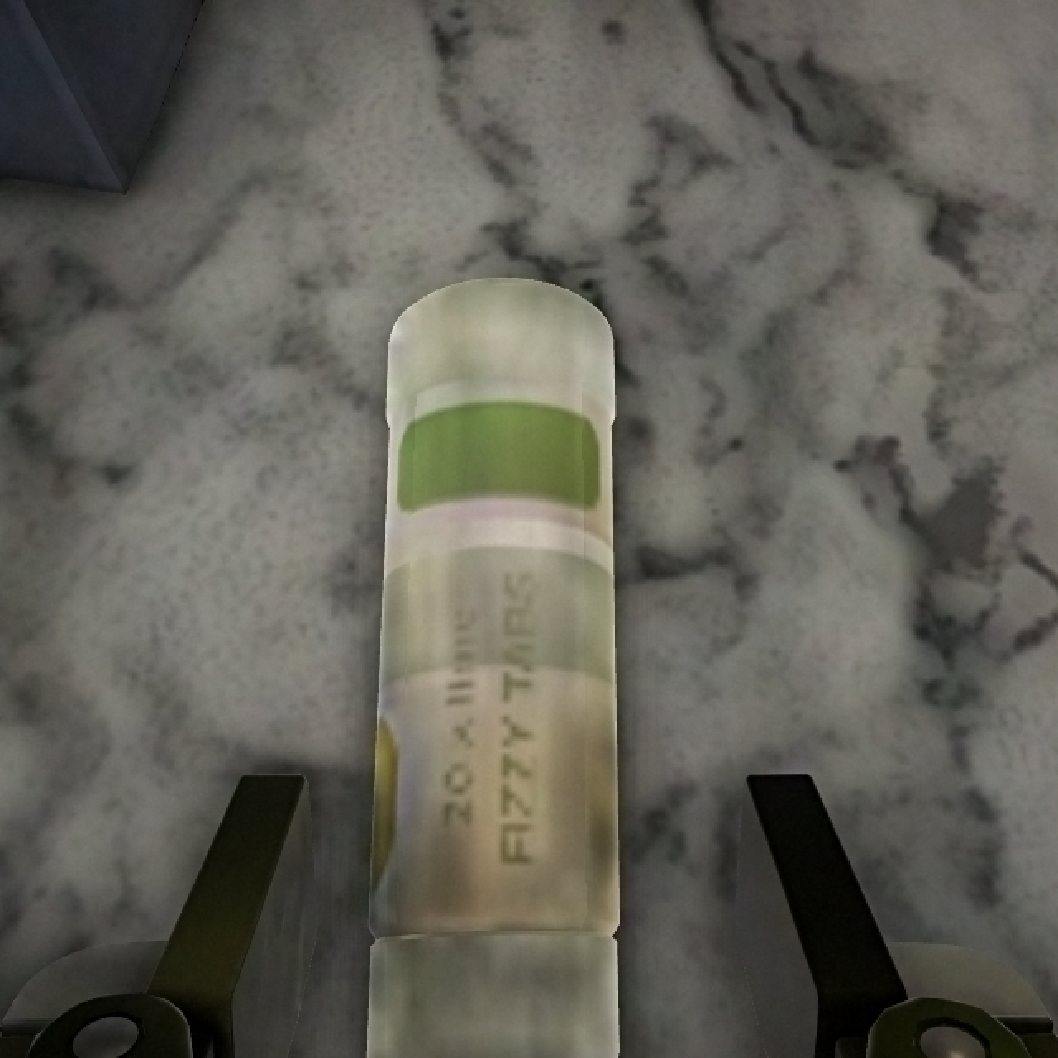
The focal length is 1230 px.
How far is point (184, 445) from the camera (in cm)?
17.9
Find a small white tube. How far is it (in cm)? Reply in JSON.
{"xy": [495, 924], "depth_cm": 12.7}
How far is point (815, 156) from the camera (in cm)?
19.9
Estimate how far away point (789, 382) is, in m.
0.18
